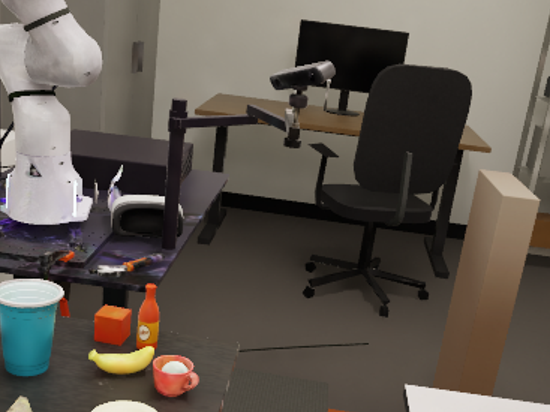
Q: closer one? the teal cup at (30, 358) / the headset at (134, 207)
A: The teal cup
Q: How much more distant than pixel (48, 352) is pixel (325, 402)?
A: Around 1.52 m
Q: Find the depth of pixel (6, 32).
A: Around 1.51 m
